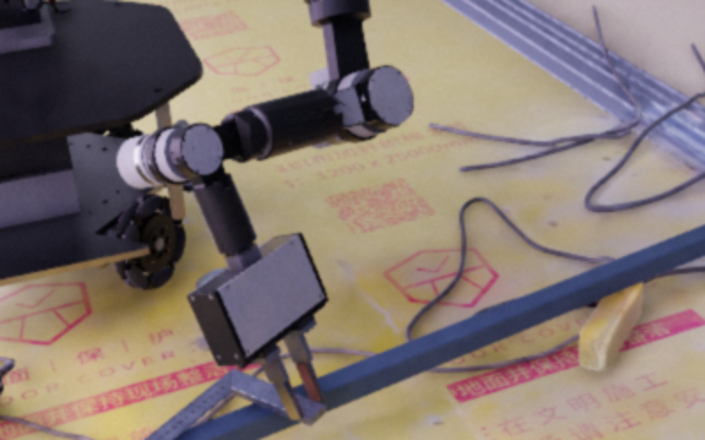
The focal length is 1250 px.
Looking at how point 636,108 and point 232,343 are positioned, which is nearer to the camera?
point 232,343

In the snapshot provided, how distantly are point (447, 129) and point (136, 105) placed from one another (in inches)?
30.00

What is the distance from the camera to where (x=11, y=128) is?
1.57 m

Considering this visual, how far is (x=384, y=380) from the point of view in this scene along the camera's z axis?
1.45 meters

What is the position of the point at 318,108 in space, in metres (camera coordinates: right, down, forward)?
(-0.038, -0.126, 1.422)

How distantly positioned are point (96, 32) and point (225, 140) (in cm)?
59.2

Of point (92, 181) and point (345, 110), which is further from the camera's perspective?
point (92, 181)

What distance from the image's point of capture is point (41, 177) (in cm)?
173.1

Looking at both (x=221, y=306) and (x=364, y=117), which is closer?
(x=221, y=306)

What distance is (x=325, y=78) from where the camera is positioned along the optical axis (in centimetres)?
160.8

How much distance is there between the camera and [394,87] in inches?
60.62

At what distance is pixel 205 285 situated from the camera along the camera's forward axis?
129.0cm

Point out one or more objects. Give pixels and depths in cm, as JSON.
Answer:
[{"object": "yellow block", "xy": [599, 341], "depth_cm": 154.0}, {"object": "grey steel square ruler", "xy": [271, 402], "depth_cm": 137.0}, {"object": "dark grey metal bar", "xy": [569, 297], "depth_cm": 156.8}]

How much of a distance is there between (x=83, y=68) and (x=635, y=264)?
0.79 m

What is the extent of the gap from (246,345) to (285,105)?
0.938 ft

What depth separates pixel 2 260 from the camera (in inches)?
65.50

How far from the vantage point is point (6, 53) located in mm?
1809

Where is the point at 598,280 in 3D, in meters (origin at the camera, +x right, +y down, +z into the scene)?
(0.314, 0.077, 1.589)
